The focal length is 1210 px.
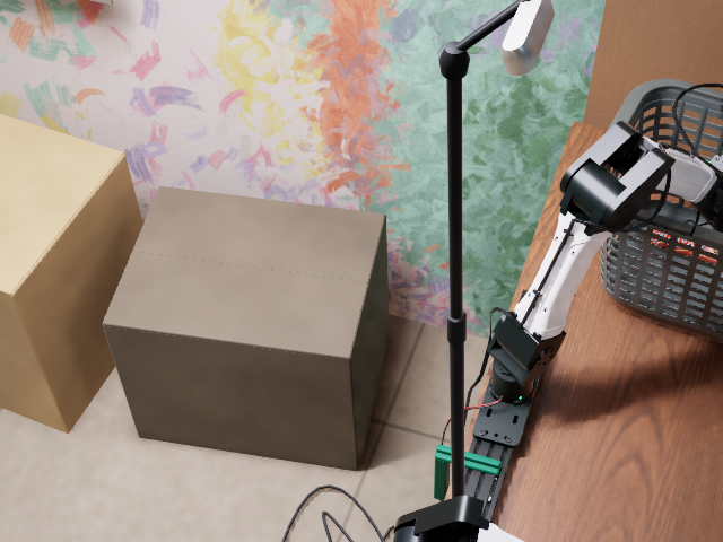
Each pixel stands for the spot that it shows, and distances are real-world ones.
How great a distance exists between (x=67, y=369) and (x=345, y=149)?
767 mm

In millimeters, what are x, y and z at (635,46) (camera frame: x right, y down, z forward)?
(466, -381, 2064)

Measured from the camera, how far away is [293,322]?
2.37 metres

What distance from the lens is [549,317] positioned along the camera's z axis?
169.4cm

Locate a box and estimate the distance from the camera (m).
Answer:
(249, 351), 2.356 m

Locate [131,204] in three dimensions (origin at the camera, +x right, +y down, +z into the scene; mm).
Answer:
(-505, -145, 2667)

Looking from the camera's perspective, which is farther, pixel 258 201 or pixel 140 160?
pixel 140 160

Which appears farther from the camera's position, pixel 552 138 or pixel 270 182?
pixel 270 182

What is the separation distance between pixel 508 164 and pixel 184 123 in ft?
2.37

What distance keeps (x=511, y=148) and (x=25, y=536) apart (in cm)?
129.3

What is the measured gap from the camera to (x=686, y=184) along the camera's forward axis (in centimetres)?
169.7

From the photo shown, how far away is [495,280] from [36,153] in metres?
1.03

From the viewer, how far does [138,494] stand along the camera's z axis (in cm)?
261.3

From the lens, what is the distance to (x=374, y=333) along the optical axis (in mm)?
2596

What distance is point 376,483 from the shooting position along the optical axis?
102.71 inches

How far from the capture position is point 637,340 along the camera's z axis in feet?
6.29

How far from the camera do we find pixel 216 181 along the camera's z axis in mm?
2745

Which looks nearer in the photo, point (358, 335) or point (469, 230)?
point (358, 335)
